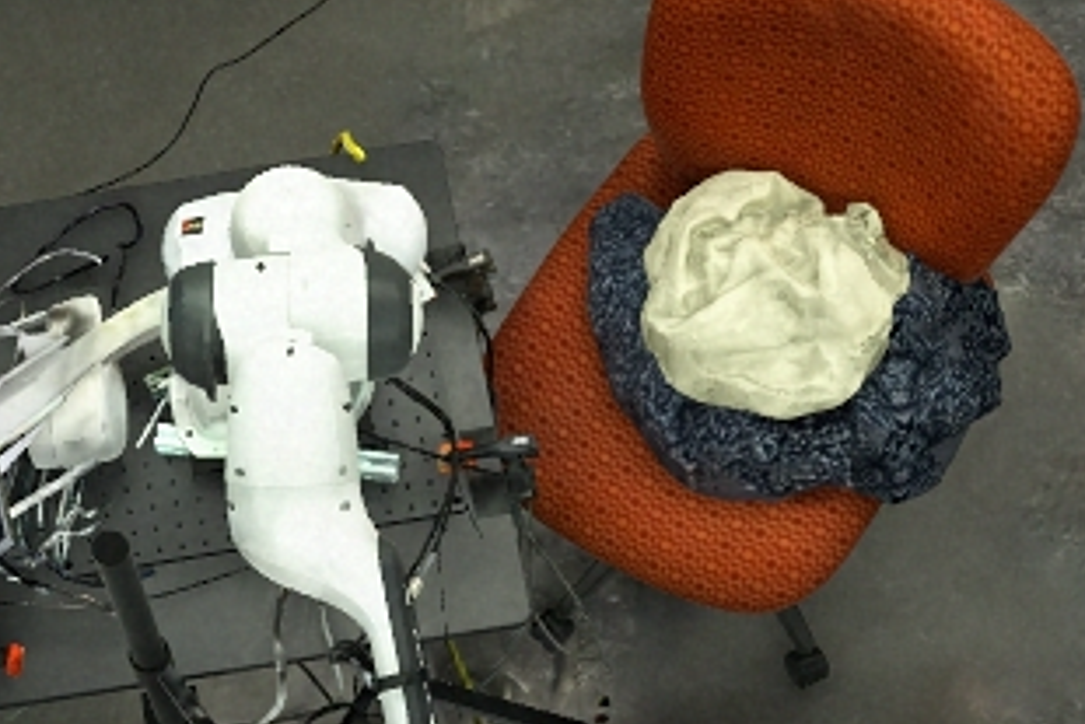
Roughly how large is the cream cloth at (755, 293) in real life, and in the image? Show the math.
Physical size ≈ 30.7 cm
Edge pixels: (644, 256), (888, 337)
Size in pixels = √((888 − 644)² + (337 − 256)²) = 257 px
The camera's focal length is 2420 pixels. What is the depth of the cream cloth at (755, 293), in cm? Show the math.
Depth = focal length × physical size ÷ size in pixels = 2420 × 30.7 ÷ 257 = 289.1 cm
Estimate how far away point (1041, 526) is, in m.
3.402
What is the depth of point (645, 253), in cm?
288.3
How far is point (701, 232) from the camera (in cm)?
283.8
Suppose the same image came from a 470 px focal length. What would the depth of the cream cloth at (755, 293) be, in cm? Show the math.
Depth = focal length × physical size ÷ size in pixels = 470 × 30.7 ÷ 257 = 56.1 cm
